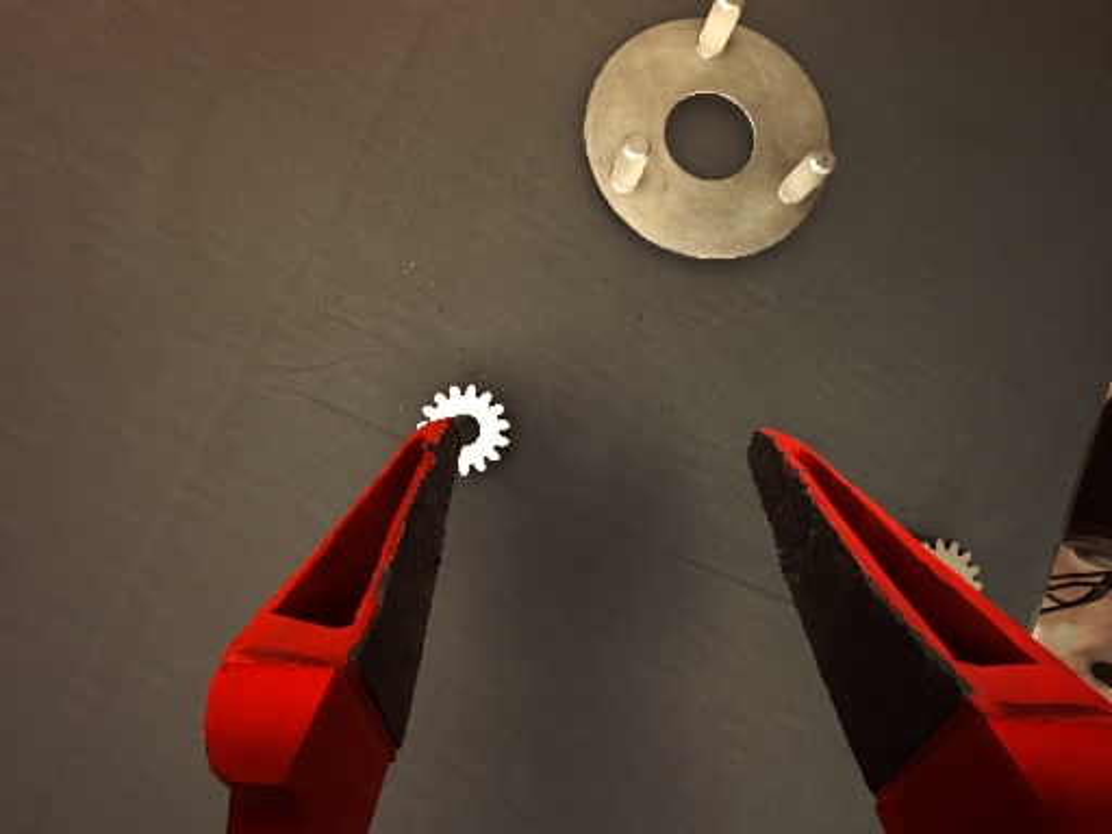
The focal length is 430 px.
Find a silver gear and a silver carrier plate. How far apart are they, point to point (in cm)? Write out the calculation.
Silver gear: pixel (468, 463), depth ≈ 19.7 cm
Silver carrier plate: pixel (752, 90), depth ≈ 23.9 cm
Difference in the image plane ≈ 25.1 cm
Depth difference = 23.9 - 19.7 = 4.2 cm
Straight-line distance = √(difference in the image plane² + depth difference²) = √(25.1² + 4.2²) = 25.4 cm
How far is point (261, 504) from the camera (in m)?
0.214
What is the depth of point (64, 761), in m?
0.200
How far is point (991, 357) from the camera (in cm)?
24.7
